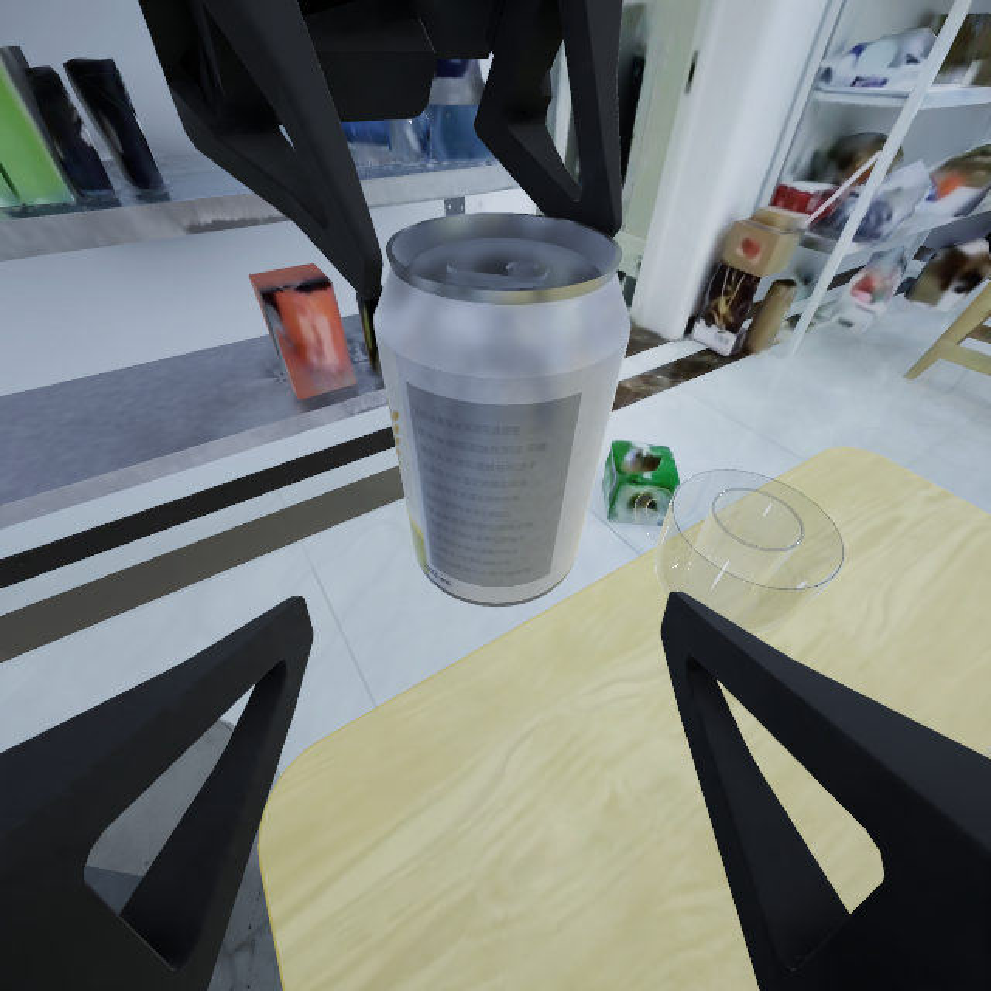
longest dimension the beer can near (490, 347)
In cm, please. 12.0 cm
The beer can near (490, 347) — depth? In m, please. 0.093 m
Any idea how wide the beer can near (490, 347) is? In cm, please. 5.8 cm
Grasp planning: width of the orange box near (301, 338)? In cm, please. 13.5 cm
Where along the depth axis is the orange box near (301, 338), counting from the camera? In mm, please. 829 mm
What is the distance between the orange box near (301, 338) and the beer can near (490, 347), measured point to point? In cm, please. 85.7 cm
